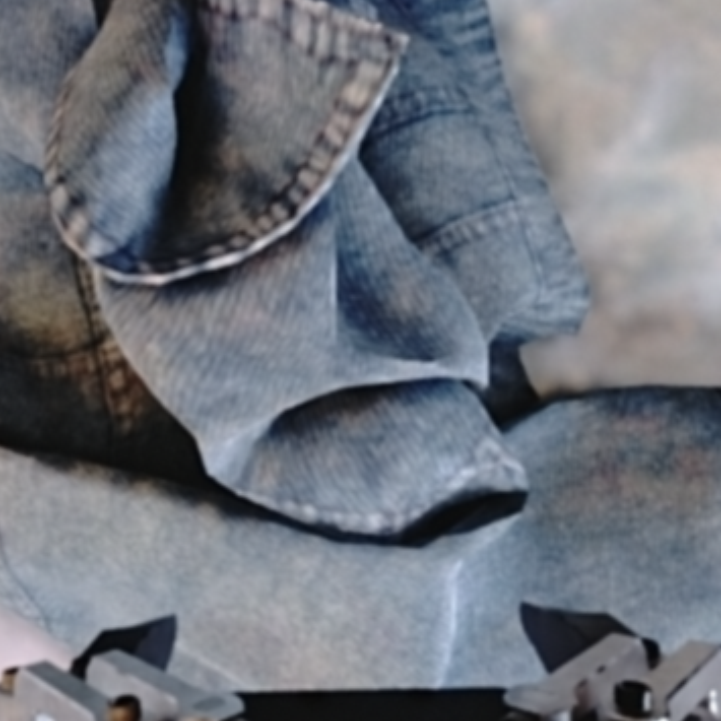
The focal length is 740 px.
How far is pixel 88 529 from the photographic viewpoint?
239 millimetres

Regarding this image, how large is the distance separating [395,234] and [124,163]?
87mm

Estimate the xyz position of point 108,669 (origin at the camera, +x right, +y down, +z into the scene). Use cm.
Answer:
(-4.7, 5.7, 12.8)

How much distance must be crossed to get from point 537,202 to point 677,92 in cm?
10.1

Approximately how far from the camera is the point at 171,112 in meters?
0.170

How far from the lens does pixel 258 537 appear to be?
0.720 feet

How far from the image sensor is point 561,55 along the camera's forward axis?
381 mm

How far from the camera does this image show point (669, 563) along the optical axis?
1.010 feet

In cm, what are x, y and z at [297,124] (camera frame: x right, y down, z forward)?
(-1.6, -5.4, 17.7)

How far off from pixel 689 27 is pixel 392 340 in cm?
25.4

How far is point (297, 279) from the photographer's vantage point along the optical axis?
0.606 feet

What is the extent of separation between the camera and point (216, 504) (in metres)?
0.223

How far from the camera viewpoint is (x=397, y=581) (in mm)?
222

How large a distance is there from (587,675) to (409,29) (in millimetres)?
281

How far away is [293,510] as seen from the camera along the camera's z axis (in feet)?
0.716

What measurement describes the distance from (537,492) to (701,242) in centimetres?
14.9

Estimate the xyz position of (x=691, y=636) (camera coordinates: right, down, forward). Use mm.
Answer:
(133, 113, 306)
